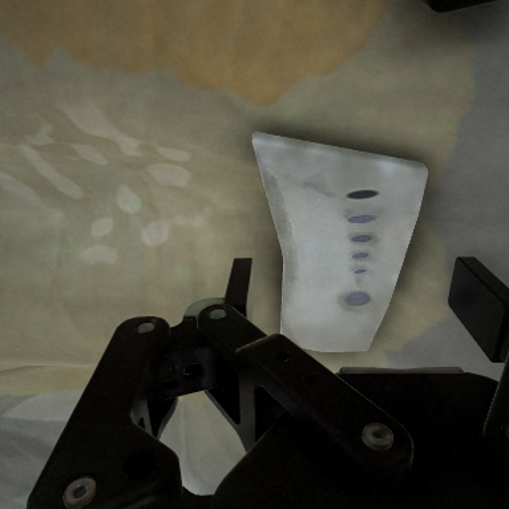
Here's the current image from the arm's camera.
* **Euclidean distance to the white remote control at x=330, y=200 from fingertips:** 2.9 centimeters.
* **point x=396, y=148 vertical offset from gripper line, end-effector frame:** Up 4.5 centimeters.
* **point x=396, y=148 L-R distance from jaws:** Right 2.0 centimeters.
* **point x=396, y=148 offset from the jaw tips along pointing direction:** 1.9 centimeters.
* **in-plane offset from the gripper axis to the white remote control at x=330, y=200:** Left 0.6 centimeters, up 2.5 centimeters.
